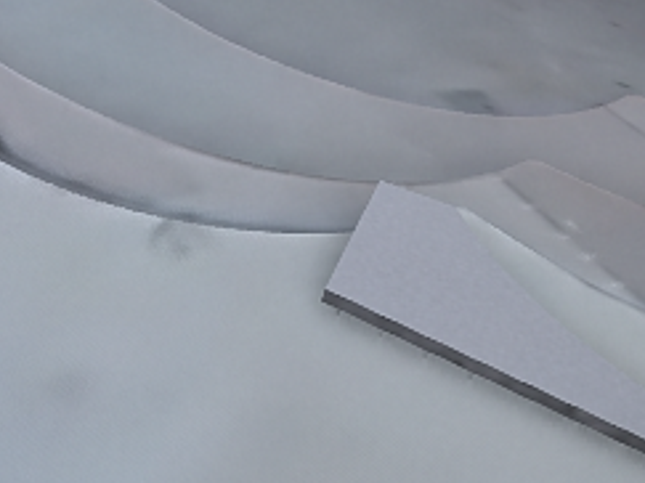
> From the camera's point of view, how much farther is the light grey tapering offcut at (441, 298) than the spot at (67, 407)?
About 61 mm
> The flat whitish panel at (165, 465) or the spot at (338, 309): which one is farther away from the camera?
The spot at (338, 309)
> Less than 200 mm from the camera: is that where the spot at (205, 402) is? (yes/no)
No
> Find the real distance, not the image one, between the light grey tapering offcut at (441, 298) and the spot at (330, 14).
About 288 mm
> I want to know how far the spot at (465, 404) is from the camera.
About 376 mm
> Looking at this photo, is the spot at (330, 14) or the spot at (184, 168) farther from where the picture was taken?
The spot at (330, 14)
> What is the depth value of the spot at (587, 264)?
About 457 mm
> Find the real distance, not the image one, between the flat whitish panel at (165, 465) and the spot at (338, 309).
About 87 mm
